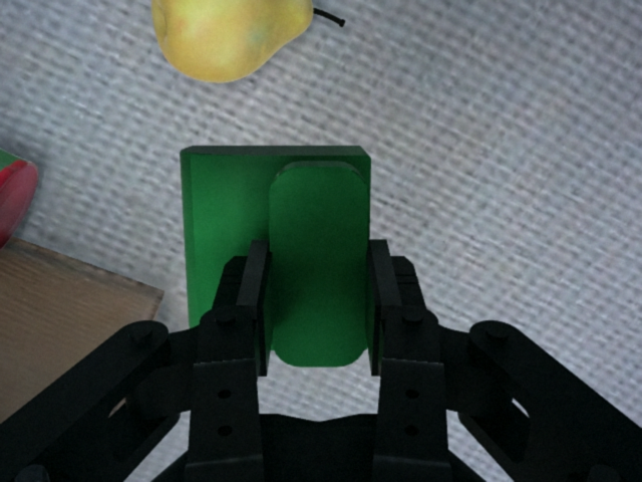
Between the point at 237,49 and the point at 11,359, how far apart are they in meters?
0.21

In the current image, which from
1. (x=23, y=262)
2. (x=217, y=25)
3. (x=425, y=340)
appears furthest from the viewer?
(x=23, y=262)

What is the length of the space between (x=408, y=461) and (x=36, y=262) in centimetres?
39.3

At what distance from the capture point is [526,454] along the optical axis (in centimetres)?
12.2

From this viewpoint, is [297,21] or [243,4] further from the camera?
[297,21]

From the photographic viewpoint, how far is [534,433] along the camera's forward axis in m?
0.12

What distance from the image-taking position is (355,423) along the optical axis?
0.371 ft

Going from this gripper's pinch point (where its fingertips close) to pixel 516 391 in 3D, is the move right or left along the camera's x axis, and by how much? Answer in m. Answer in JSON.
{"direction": "right", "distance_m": 0.040}

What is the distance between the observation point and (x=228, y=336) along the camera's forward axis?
13.3 centimetres

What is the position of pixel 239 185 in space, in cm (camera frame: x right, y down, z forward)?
(-2.4, -1.7, 18.1)

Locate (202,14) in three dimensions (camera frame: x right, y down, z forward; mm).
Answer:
(-63, -119, 319)

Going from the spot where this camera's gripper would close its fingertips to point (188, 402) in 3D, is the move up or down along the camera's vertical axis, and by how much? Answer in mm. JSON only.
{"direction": "down", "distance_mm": 26}

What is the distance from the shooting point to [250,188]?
0.594 ft

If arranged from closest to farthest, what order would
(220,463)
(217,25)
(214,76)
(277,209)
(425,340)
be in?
(220,463) → (425,340) → (277,209) → (217,25) → (214,76)

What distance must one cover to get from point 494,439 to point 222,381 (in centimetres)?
6.2

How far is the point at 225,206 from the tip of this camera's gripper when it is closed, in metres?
0.04

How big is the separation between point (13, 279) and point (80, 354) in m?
0.08

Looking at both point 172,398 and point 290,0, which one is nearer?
point 172,398

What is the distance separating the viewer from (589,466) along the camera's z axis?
0.11 metres

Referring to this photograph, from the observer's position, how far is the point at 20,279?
39.9 centimetres

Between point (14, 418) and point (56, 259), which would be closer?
point (14, 418)

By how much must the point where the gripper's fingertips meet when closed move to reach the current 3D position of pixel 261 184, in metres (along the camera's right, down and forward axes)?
(-0.017, -0.028, 0.003)

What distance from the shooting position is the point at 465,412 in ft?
0.45

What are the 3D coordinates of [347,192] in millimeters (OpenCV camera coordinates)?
(7, -13, 165)

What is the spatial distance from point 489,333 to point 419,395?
0.03m

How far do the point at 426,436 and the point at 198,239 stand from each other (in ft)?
0.37

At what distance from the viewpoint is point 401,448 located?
3.89 inches
